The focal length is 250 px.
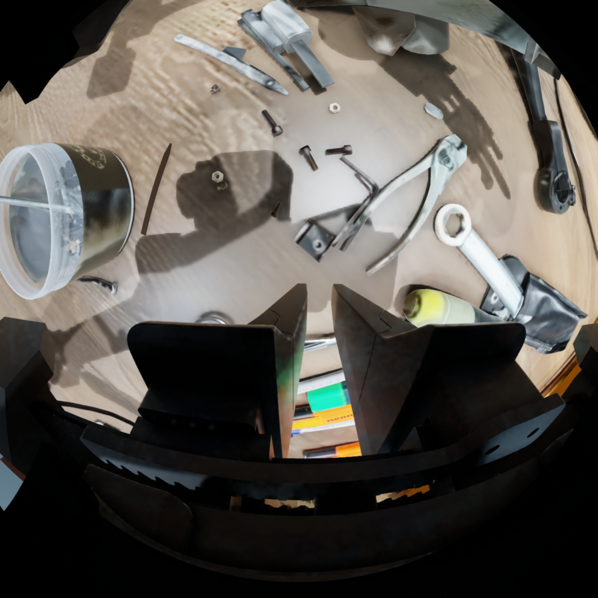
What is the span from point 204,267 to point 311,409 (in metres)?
0.153

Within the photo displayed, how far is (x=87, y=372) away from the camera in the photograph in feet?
0.712

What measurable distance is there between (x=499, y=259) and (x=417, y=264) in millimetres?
90

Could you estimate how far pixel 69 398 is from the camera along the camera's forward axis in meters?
0.241

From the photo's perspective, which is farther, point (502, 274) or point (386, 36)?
point (502, 274)

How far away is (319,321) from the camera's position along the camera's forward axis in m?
0.192

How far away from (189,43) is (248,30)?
0.043 m

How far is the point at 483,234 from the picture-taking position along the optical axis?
16.4 cm

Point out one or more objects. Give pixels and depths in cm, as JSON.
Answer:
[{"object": "small square metal plate", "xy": [312, 235], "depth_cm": 16.2}, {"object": "long thin metal strip", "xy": [242, 66], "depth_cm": 11.2}, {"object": "steel pliers", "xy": [441, 166], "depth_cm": 13.5}]

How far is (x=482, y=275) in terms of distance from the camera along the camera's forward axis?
0.569 ft

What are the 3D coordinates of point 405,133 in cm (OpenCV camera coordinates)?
(7.3, -11.4, 13.6)

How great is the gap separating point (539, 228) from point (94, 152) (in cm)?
37.7

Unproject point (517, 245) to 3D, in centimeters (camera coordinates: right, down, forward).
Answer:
(20.4, -4.9, 16.7)

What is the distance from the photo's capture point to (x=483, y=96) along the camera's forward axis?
0.115m

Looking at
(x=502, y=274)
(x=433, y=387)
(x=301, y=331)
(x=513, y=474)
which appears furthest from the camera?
(x=502, y=274)

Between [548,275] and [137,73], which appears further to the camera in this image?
[548,275]

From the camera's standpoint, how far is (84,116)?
11.3cm

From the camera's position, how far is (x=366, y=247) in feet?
0.556
